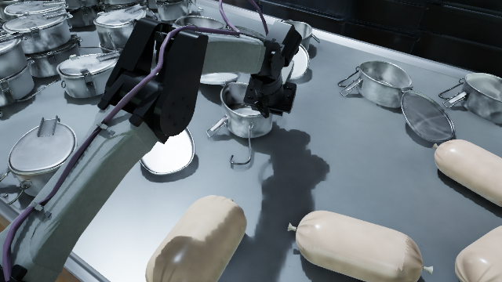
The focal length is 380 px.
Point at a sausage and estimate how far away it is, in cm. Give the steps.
Position in the image: (452, 154)
Endpoints: (462, 184), (483, 148)
Span in pixels = sqrt((483 - 462)^2 + (184 - 148)^2) = 42 px
Actual span: about 8.1 cm
Depth = focal length * actual span / span in pixels = 380 * 8.1 / 42 = 73.3 cm
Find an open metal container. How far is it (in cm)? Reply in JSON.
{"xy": [488, 98], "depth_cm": 94.6}
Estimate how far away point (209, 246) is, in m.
0.541
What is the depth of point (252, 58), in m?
0.588
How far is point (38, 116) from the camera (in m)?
0.919
